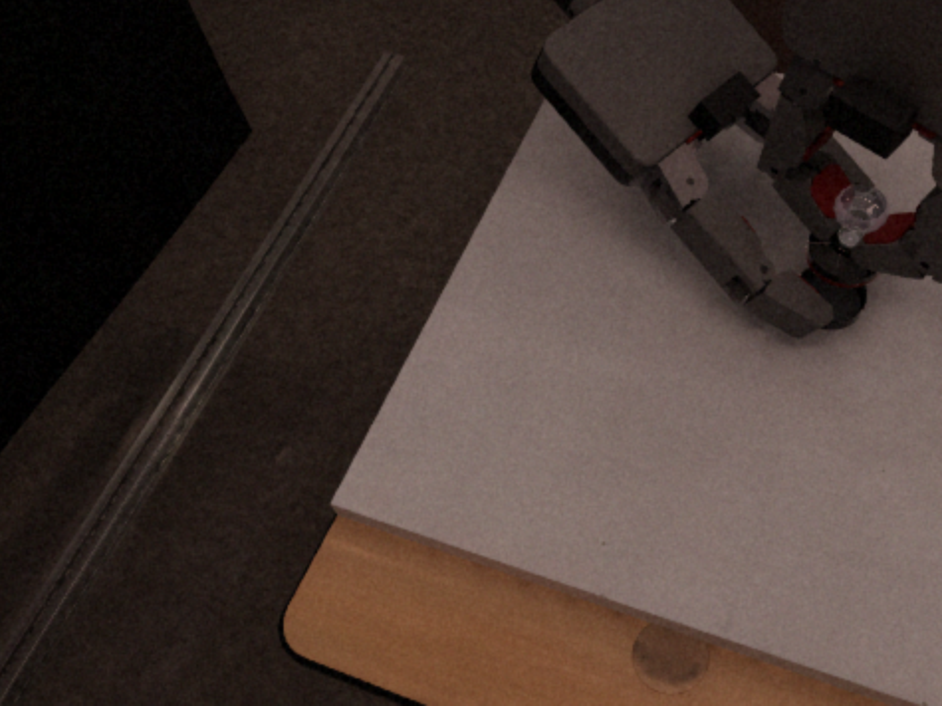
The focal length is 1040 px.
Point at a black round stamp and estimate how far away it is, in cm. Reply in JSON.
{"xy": [857, 219], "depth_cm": 65.7}
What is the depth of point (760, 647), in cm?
62.6
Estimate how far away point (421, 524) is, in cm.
69.2
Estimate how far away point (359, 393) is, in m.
1.474
